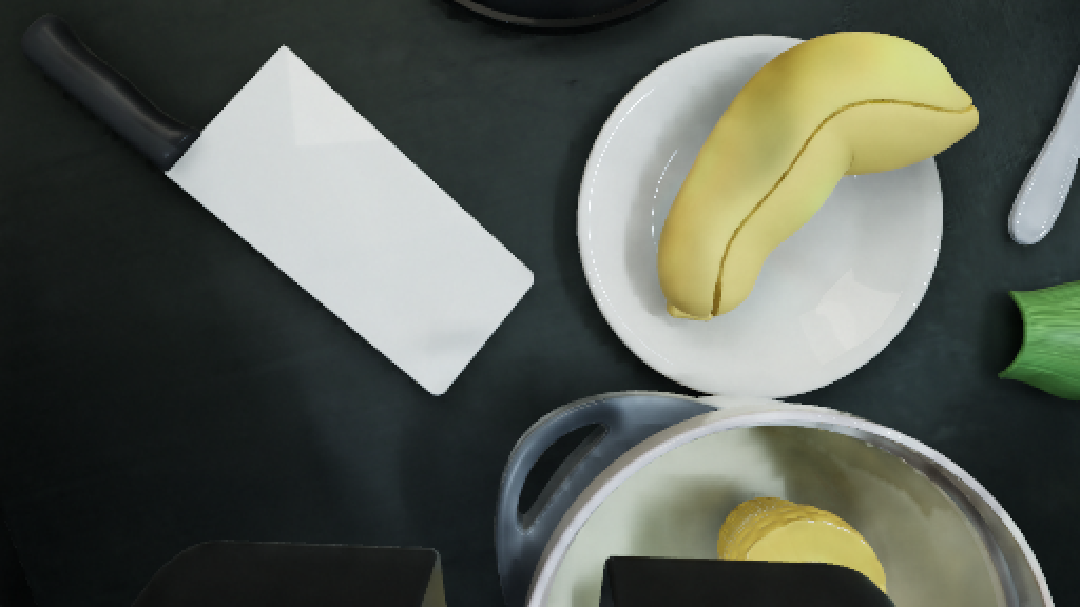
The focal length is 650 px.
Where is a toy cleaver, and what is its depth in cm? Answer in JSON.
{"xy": [311, 142], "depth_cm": 19.0}
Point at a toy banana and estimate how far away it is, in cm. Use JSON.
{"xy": [832, 129], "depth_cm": 15.2}
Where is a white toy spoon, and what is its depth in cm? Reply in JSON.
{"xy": [1064, 142], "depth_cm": 18.4}
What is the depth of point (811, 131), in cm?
15.2
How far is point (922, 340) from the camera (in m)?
0.192
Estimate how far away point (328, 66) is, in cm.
19.4
